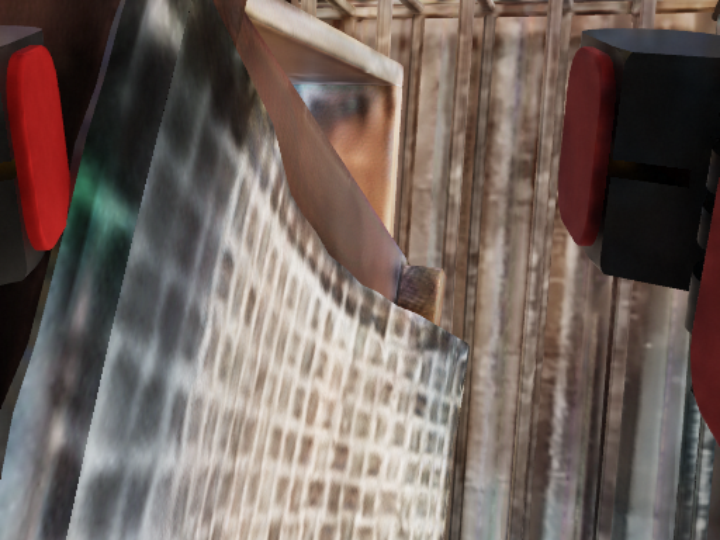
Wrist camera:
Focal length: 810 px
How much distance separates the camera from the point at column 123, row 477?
189 millimeters.
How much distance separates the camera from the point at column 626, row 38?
148 millimeters.
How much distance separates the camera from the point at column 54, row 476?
154 millimeters.
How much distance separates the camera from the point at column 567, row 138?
159 millimeters.
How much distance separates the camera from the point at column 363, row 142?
614 millimeters.
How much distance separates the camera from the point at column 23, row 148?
131 millimeters.
